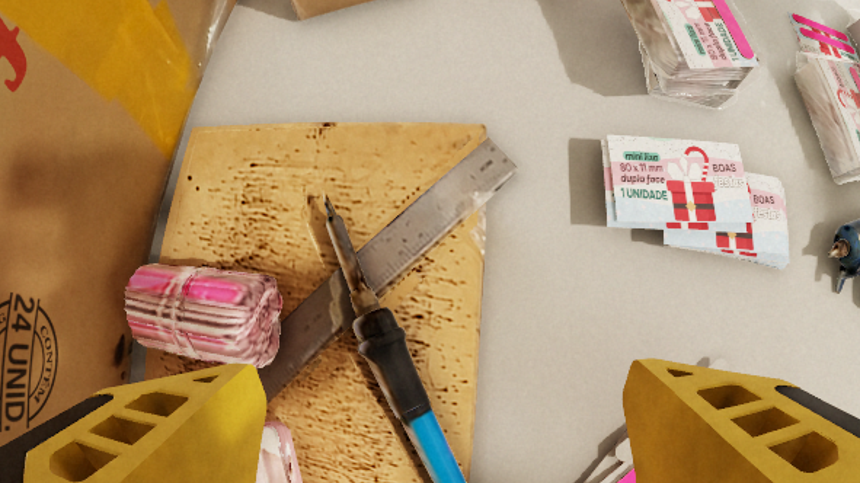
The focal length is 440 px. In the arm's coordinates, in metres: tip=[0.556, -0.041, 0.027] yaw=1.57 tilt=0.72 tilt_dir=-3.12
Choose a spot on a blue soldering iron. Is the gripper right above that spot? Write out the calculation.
Blue soldering iron: pixel (403, 397)
Spot straight below the gripper: (451, 363)
Error right in the picture ≈ -0.022 m
Error up in the picture ≈ -0.015 m
Picture right, in the arm's axes = (cos(yaw), sin(yaw)) = (cos(1.57), sin(1.57)) = (0.001, 1.000)
Picture up, in the arm's axes = (-sin(yaw), cos(yaw)) = (-1.000, 0.001)
Move = error right × picture right + error up × picture up = -0.022 × (0.001, 1.000) + (-0.015) × (-1.000, 0.001) = (0.015, -0.022) m
New position = tip + move = (0.556, -0.041) + (0.015, -0.022) = (0.571, -0.063) m
Length of the move = √(0.015² + (-0.022)²) = 0.027 m
Lined up (within 0.02 m)? 0.027 ≥ 0.02, so no
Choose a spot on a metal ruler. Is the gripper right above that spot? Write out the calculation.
Metal ruler: pixel (448, 213)
Spot straight below the gripper: (451, 363)
Error right in the picture ≈ 0.000 m
Error up in the picture ≈ 0.078 m
Picture right, in the arm's axes = (cos(yaw), sin(yaw)) = (cos(1.57), sin(1.57)) = (0.001, 1.000)
Picture up, in the arm's axes = (-sin(yaw), cos(yaw)) = (-1.000, 0.001)
Move = error right × picture right + error up × picture up = 0.000 × (0.001, 1.000) + 0.078 × (-1.000, 0.001) = (-0.078, 0.000) m
New position = tip + move = (0.556, -0.041) + (-0.078, 0.000) = (0.478, -0.041) m
Length of the move = √((-0.078)² + 0.000²) = 0.078 m
Lined up (within 0.02 m)? 0.078 ≥ 0.02, so no
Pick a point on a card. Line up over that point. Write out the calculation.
Card: pixel (668, 189)
Spot straight below the gripper: (451, 363)
Error right in the picture ≈ 0.120 m
Error up in the picture ≈ 0.084 m
Picture right, in the arm's axes = (cos(yaw), sin(yaw)) = (cos(1.57), sin(1.57)) = (0.001, 1.000)
Picture up, in the arm's axes = (-sin(yaw), cos(yaw)) = (-1.000, 0.001)
Move = error right × picture right + error up × picture up = 0.120 × (0.001, 1.000) + 0.084 × (-1.000, 0.001) = (-0.084, 0.120) m
New position = tip + move = (0.556, -0.041) + (-0.084, 0.120) = (0.472, 0.079) m
Length of the move = √((-0.084)² + 0.120²) = 0.146 m
Lined up before moving (within 0.02 m)? 0.146 ≥ 0.02, so no
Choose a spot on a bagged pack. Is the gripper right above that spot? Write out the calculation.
Bagged pack: pixel (681, 25)
Spot straight below the gripper: (451, 363)
Error right in the picture ≈ 0.128 m
Error up in the picture ≈ 0.163 m
Picture right, in the arm's axes = (cos(yaw), sin(yaw)) = (cos(1.57), sin(1.57)) = (0.001, 1.000)
Picture up, in the arm's axes = (-sin(yaw), cos(yaw)) = (-1.000, 0.001)
Move = error right × picture right + error up × picture up = 0.128 × (0.001, 1.000) + 0.163 × (-1.000, 0.001) = (-0.163, 0.128) m
New position = tip + move = (0.556, -0.041) + (-0.163, 0.128) = (0.393, 0.087) m
Length of the move = √((-0.163)² + 0.128²) = 0.207 m
Lined up (within 0.02 m)? 0.207 ≥ 0.02, so no
